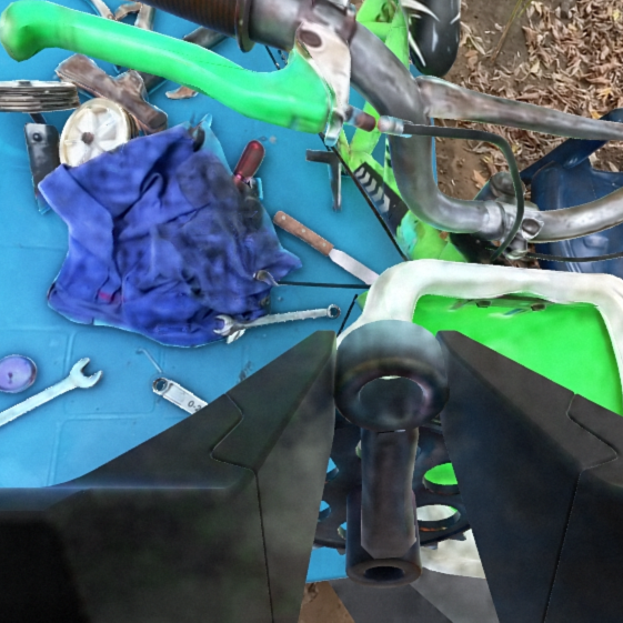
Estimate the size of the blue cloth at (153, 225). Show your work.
True span ~ 23.8 cm
Endpoints: (125, 142), (196, 346)
Span in the image = sqrt((196 - 125)**2 + (346 - 142)**2) = 216 px
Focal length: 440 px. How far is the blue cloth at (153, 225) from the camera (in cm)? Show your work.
Depth = focal length * true span / span in the image = 440 * 23.8 / 216 = 48.5 cm
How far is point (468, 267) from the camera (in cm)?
26.1
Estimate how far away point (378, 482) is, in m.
0.094
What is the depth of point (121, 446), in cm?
47.8
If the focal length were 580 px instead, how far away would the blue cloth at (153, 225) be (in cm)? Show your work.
Depth = focal length * true span / span in the image = 580 * 23.8 / 216 = 63.9 cm
